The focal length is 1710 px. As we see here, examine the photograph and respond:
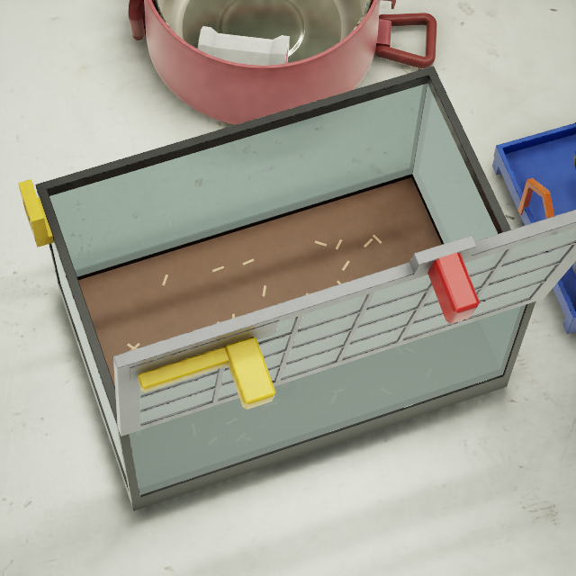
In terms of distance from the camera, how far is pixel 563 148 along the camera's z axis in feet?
3.39

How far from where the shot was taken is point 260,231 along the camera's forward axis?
1005mm

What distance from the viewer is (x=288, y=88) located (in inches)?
40.00

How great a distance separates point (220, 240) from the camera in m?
1.00

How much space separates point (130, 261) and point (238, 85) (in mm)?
123

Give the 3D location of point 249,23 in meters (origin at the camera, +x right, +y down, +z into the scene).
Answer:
(-0.024, -0.167, 1.081)

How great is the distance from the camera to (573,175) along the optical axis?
1.02 metres

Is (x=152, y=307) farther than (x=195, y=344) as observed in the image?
Yes

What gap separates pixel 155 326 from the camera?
38.44 inches

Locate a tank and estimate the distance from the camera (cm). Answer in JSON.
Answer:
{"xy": [371, 289], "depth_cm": 71.2}

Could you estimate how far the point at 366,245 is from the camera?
1.00 m

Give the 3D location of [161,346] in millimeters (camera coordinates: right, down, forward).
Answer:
(-51, 24, 695)

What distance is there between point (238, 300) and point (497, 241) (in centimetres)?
29.1

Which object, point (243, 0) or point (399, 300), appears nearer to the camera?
point (399, 300)

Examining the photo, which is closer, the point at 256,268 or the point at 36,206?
the point at 36,206

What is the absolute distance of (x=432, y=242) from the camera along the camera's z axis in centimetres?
100.4

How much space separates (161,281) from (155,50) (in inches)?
6.04

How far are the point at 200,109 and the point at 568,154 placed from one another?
226mm
